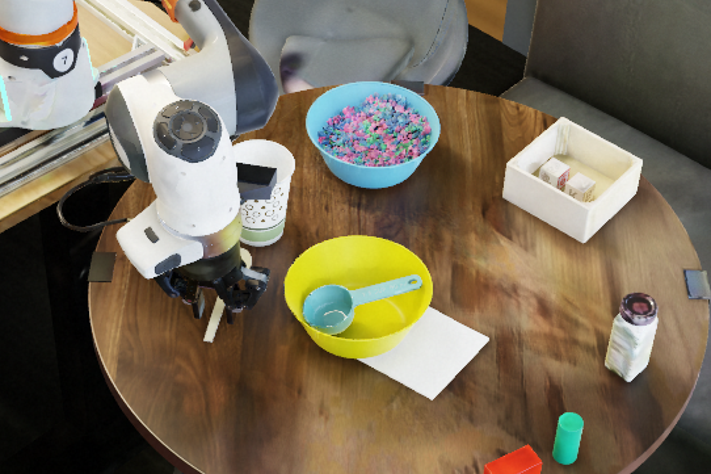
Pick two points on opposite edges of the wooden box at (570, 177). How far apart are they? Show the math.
Real size ≈ 15.4 cm
Opposite edges: (522, 150), (622, 207)
Size in pixels = sqrt((622 - 522)^2 + (207 - 150)^2) = 115 px
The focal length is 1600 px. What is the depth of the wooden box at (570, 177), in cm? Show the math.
Distance from the camera = focal length * real size / size in pixels = 1600 * 15.4 / 115 = 214.3 cm
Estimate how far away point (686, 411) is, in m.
2.737
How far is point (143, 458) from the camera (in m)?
3.021
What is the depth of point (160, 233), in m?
1.705
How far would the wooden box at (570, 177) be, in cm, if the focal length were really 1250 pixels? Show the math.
Distance from the camera = focal length * real size / size in pixels = 1250 * 15.4 / 115 = 167.4 cm
